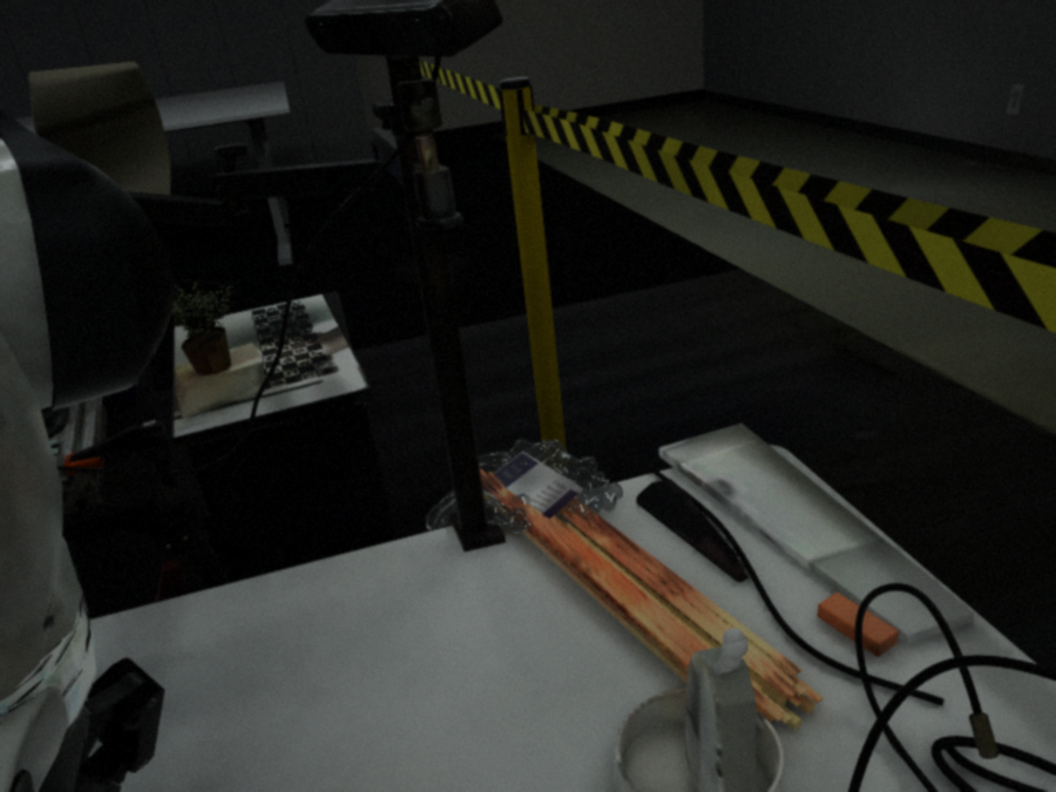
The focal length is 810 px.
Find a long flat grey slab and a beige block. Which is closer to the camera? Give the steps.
Long flat grey slab: at (876, 563), depth ≈ 63.2 cm
Beige block: at (248, 360), depth ≈ 105.4 cm
Compare the depths: 63.2 < 105.4
Closer to the camera: long flat grey slab
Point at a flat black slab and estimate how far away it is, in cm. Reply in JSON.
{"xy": [690, 525], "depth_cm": 69.4}
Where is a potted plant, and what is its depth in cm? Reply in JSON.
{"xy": [216, 354], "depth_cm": 101.3}
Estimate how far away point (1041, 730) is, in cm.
49.8
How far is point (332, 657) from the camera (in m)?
0.62
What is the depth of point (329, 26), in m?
0.52
